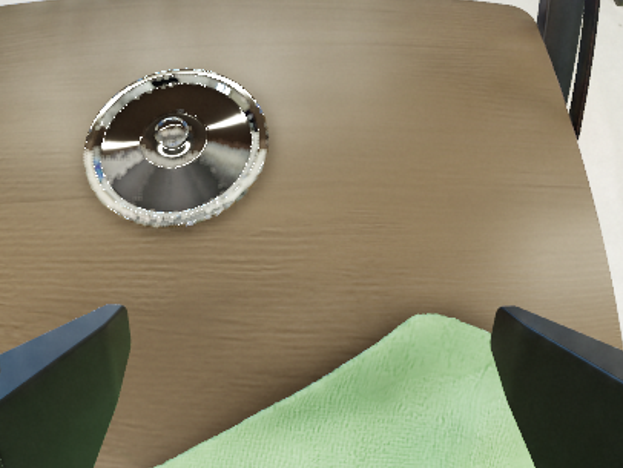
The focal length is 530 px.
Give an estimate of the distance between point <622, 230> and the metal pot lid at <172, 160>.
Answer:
They're about 1.127m apart.
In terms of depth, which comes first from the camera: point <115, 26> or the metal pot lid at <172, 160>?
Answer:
That would be the metal pot lid at <172, 160>.
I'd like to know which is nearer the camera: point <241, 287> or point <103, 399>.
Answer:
Point <103, 399> is closer to the camera.
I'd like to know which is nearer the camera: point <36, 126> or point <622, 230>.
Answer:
Should be point <36, 126>.
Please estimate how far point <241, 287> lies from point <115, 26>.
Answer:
It's about 0.189m.
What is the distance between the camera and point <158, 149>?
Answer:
About 0.257m.
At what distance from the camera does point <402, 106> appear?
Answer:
0.283m.
